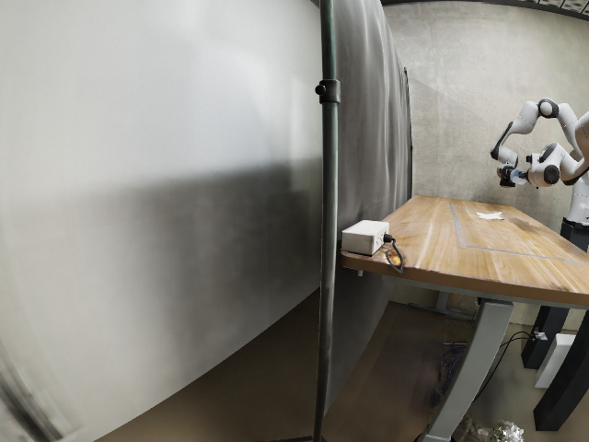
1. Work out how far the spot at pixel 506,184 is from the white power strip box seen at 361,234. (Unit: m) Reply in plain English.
Best guess: 1.19 meters.
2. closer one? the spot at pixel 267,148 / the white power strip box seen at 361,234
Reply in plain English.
Closer: the white power strip box seen at 361,234
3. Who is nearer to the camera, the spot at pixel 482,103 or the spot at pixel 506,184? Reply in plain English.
That's the spot at pixel 506,184.
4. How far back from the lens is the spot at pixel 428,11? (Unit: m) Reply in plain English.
About 1.40 meters.
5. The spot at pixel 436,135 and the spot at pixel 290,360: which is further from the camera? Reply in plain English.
It's the spot at pixel 436,135.
